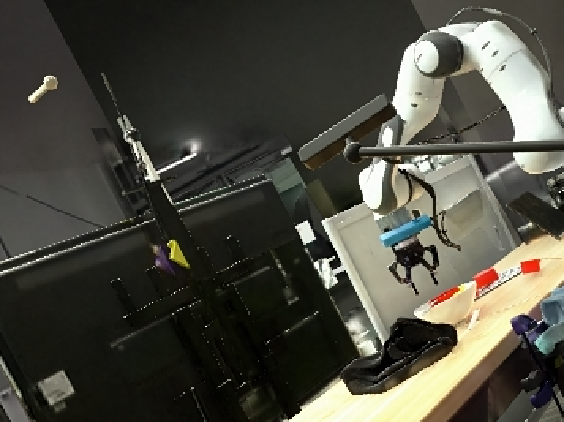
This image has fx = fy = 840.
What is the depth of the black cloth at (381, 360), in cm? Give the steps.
Actual size: about 25.9 cm
Edge pixels: (344, 383), (444, 324)
Size in pixels = sqrt((444 - 344)^2 + (383 - 324)^2) = 116 px
Depth = focal length * actual size / size in pixels = 840 * 25.9 / 116 = 187.6 cm
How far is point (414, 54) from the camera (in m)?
1.852
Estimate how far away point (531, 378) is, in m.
1.601
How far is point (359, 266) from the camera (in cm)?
267.2
